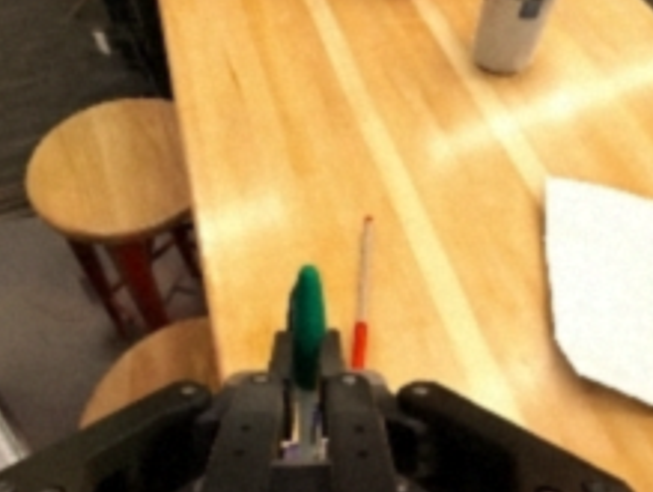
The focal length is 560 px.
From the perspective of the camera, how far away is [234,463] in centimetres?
10.6

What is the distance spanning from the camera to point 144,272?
97.7 cm

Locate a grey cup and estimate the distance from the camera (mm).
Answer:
(499, 28), 570 mm

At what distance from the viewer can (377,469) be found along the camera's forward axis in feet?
0.345

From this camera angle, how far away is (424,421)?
0.445ft

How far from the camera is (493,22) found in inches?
22.47

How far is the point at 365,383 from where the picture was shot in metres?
0.147

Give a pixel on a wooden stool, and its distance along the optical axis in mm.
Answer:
(123, 183), 937 mm

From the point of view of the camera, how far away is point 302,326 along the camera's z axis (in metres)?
0.178
